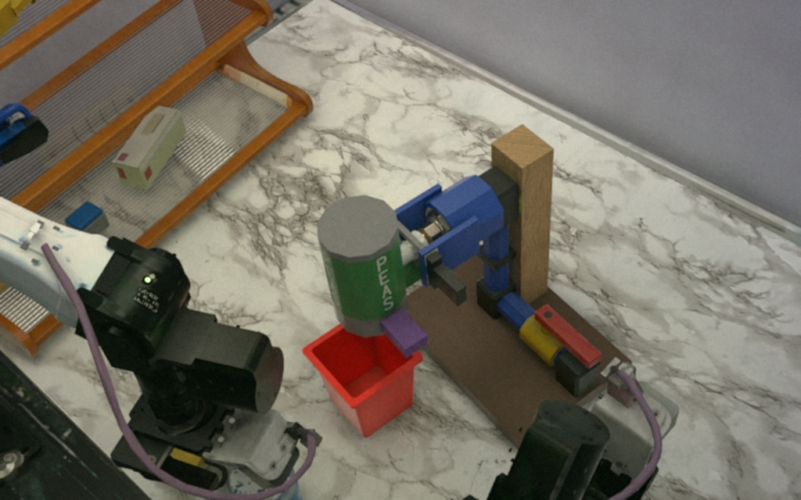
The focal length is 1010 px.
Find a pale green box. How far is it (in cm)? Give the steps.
Location: (155, 129)
Endpoints: (124, 184), (175, 109)
Apparent span = sqrt((175 - 124)^2 + (184 - 109)^2) = 91 px
Actual span ≈ 11.9 cm
Depth = focal length * actual span / apparent span = 1010 * 11.9 / 91 = 132.1 cm
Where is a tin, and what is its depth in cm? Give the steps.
Location: (353, 233)
Endpoints: (325, 271), (402, 261)
Apparent span = sqrt((402 - 325)^2 + (271 - 261)^2) = 78 px
Actual span ≈ 6.9 cm
Depth = focal length * actual span / apparent span = 1010 * 6.9 / 78 = 89.3 cm
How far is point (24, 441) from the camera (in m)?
1.077
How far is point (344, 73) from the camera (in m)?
1.434
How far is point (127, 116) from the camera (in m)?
1.171
